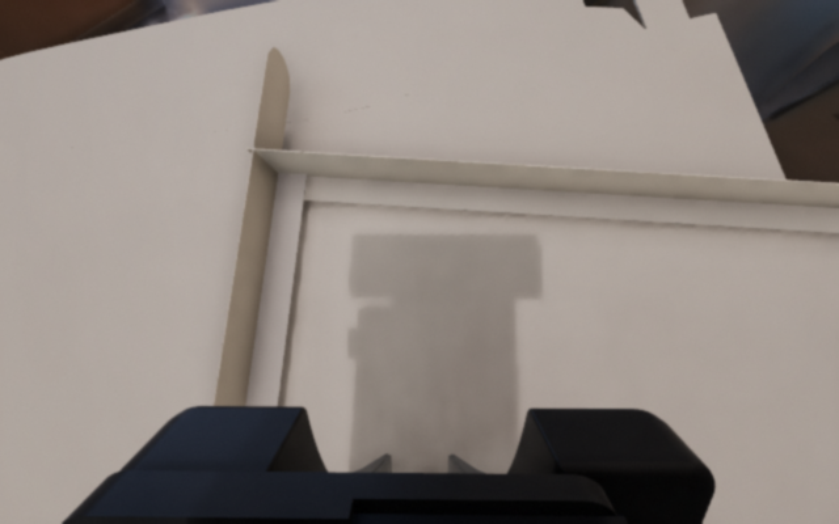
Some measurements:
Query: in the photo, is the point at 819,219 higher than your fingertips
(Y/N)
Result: Y.
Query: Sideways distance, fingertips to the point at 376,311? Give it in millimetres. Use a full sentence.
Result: Laterally, the point at 376,311 lies away from the gripper tips by 22 millimetres to the left.
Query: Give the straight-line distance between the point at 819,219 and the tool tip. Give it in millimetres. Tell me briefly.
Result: The point at 819,219 sits 236 millimetres from the gripper's fingertips.
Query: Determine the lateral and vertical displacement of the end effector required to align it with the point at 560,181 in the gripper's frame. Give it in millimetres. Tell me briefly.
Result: Shift 68 millimetres to the right and 119 millimetres up.
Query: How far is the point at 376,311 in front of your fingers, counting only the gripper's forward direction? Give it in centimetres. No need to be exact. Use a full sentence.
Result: For the fingertips to be even with the point at 376,311, the arm must advance 4 centimetres.
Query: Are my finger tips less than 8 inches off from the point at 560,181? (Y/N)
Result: Y.
